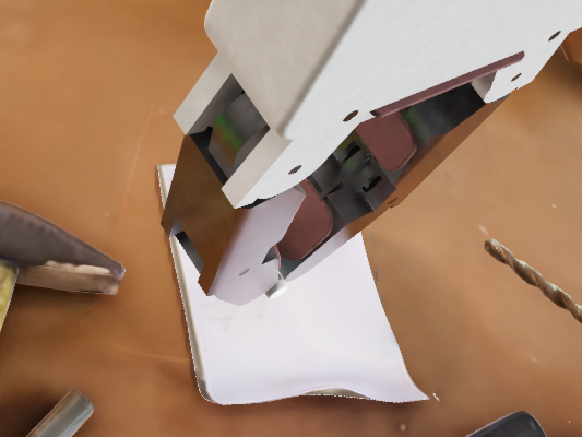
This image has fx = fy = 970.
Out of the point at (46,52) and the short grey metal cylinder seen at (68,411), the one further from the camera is the point at (46,52).
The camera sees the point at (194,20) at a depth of 560 millimetres.
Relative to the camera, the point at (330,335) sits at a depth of 473 millimetres.
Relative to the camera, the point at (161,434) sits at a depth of 418 millimetres.
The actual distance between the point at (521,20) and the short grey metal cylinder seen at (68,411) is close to 237 millimetres.
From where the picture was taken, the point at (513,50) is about 313 millimetres away.
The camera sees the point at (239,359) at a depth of 449 millimetres.
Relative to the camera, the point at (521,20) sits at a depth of 290 millimetres.
